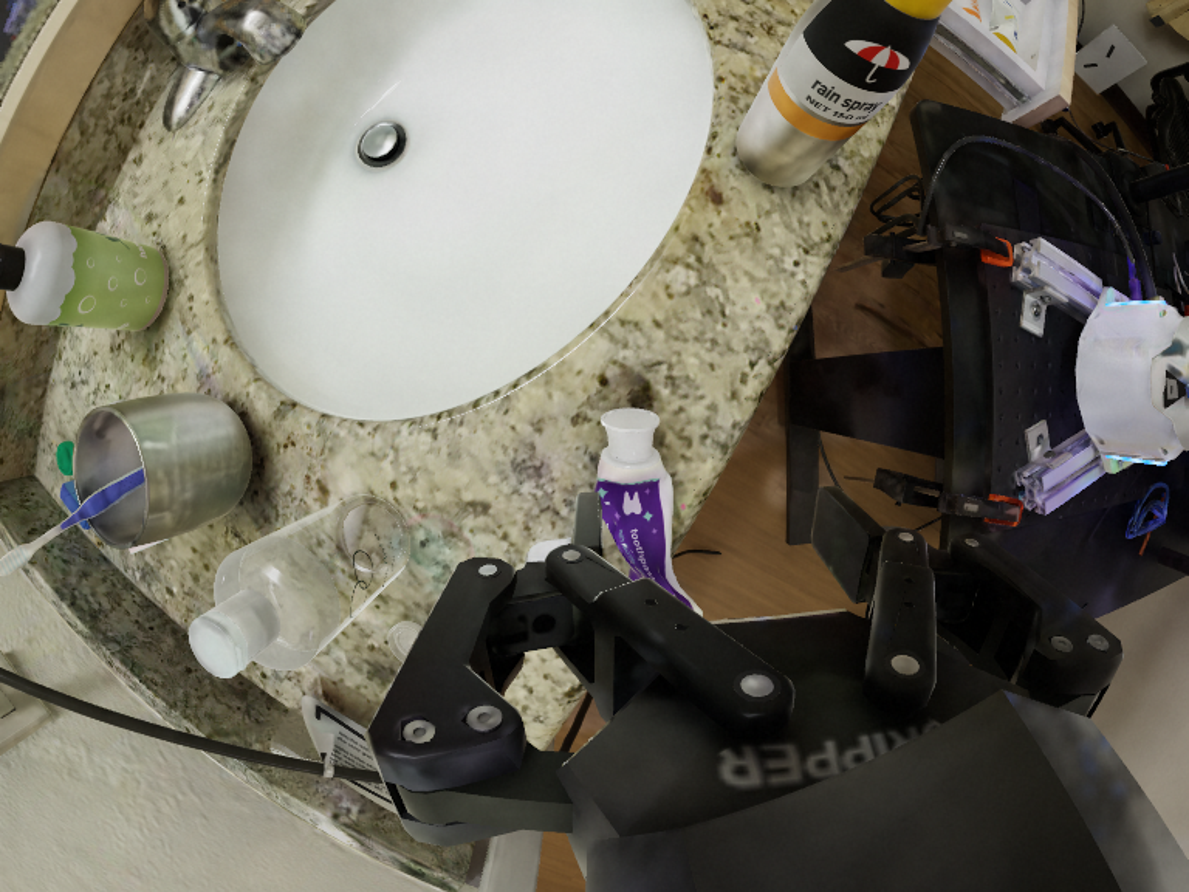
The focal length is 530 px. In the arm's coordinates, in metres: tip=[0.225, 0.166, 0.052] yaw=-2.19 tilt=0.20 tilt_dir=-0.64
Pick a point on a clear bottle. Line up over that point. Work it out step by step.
Clear bottle: at (313, 558)
Going straight down, the gripper lands at: (660, 453)
Offset right in the picture ≈ -0.160 m
Offset up in the picture ≈ -0.029 m
Picture right, in the arm's axes = (cos(yaw), sin(yaw)) = (cos(-2.19), sin(-2.19)) = (-0.580, -0.814)
Picture up, in the arm's axes = (-sin(yaw), cos(yaw)) = (0.814, -0.580)
Move = offset right * picture right + offset up * picture up = -0.160 * (-0.580, -0.814) + (-0.029) * (0.814, -0.580) = (0.069, 0.147) m
New position = tip + move = (0.225, 0.166) + (0.069, 0.147) = (0.294, 0.313) m
Distance to move = sqrt(0.069^2 + 0.147^2) = 0.162 m
Lined up before moving (within 0.02 m)? 0.162 >= 0.02, so no
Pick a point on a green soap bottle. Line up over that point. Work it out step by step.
Green soap bottle: at (123, 284)
Going straight down, the gripper lands at: (660, 453)
Offset right in the picture ≈ -0.353 m
Offset up in the picture ≈ 0.127 m
Picture right, in the arm's axes = (cos(yaw), sin(yaw)) = (cos(-2.19), sin(-2.19)) = (-0.580, -0.814)
Picture up, in the arm's axes = (-sin(yaw), cos(yaw)) = (0.814, -0.580)
Move = offset right * picture right + offset up * picture up = -0.353 * (-0.580, -0.814) + 0.127 * (0.814, -0.580) = (0.308, 0.214) m
New position = tip + move = (0.225, 0.166) + (0.308, 0.214) = (0.533, 0.380) m
Distance to move = sqrt(0.308^2 + 0.214^2) = 0.375 m
Lined up before moving (within 0.02 m)? 0.375 >= 0.02, so no
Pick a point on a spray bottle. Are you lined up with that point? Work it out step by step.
Spray bottle: at (847, 61)
Going straight down, the gripper lands at: (660, 453)
Offset right in the picture ≈ 0.064 m
Offset up in the picture ≈ 0.168 m
Picture right, in the arm's axes = (cos(yaw), sin(yaw)) = (cos(-2.19), sin(-2.19)) = (-0.580, -0.814)
Picture up, in the arm's axes = (-sin(yaw), cos(yaw)) = (0.814, -0.580)
Move = offset right * picture right + offset up * picture up = 0.064 * (-0.580, -0.814) + 0.168 * (0.814, -0.580) = (0.100, -0.150) m
New position = tip + move = (0.225, 0.166) + (0.100, -0.150) = (0.325, 0.016) m
Distance to move = sqrt(0.100^2 + (-0.150)^2) = 0.180 m
Lined up (within 0.02 m)? 0.180 >= 0.02, so no
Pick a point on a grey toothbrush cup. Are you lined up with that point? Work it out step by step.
Grey toothbrush cup: at (166, 432)
Going straight down, the gripper lands at: (660, 453)
Offset right in the picture ≈ -0.265 m
Offset up in the picture ≈ 0.027 m
Picture right, in the arm's axes = (cos(yaw), sin(yaw)) = (cos(-2.19), sin(-2.19)) = (-0.580, -0.814)
Picture up, in the arm's axes = (-sin(yaw), cos(yaw)) = (0.814, -0.580)
Move = offset right * picture right + offset up * picture up = -0.265 * (-0.580, -0.814) + 0.027 * (0.814, -0.580) = (0.176, 0.200) m
New position = tip + move = (0.225, 0.166) + (0.176, 0.200) = (0.401, 0.366) m
Distance to move = sqrt(0.176^2 + 0.200^2) = 0.266 m
Lined up (within 0.02 m)? 0.266 >= 0.02, so no
